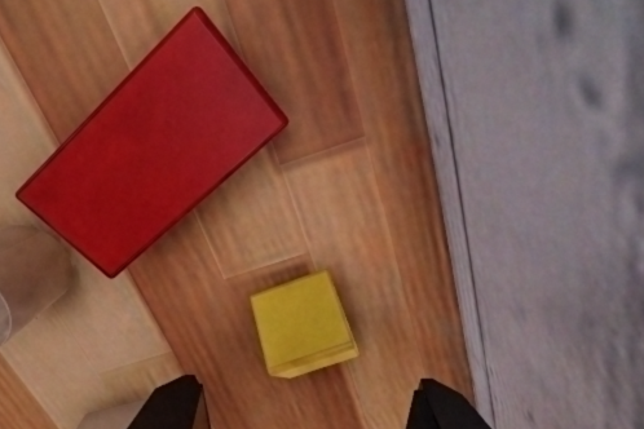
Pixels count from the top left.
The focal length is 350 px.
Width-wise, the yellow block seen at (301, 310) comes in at 2.9 cm.
